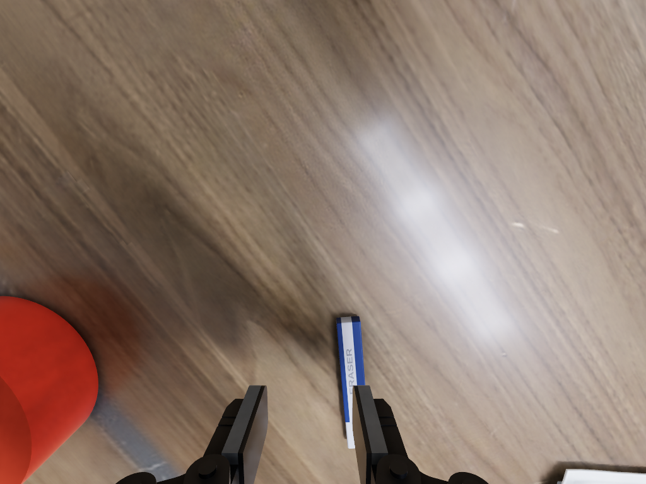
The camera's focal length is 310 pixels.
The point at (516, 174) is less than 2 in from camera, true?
No

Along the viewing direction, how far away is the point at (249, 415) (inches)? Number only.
4.4

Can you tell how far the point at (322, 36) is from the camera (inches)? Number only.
5.6

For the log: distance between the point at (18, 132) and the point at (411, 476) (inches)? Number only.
8.5

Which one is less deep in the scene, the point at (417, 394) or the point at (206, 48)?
point at (206, 48)

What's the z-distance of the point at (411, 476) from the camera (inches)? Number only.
3.4

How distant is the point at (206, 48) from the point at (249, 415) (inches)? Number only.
6.1

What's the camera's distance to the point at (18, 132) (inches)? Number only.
6.0

